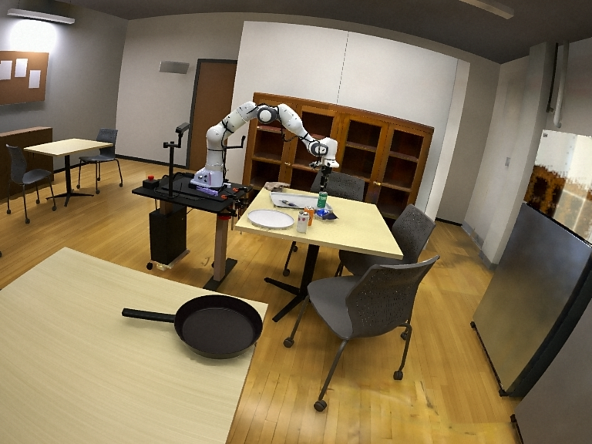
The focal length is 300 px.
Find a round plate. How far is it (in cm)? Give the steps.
Pixel: (260, 217)
Edge pixels: (247, 216), (294, 222)
Apparent size = √((294 - 247)² + (222 - 216)²) = 47 px
Physical size ≈ 26.5 cm
Depth = focal length · physical size / apparent size = 300 · 26.5 / 47 = 169.1 cm
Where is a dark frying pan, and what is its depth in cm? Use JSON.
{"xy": [208, 325], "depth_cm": 82.0}
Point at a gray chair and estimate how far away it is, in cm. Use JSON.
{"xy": [338, 303], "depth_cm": 152.2}
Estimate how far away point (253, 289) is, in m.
2.238
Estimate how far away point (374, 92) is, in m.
2.972
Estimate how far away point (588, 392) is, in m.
0.708
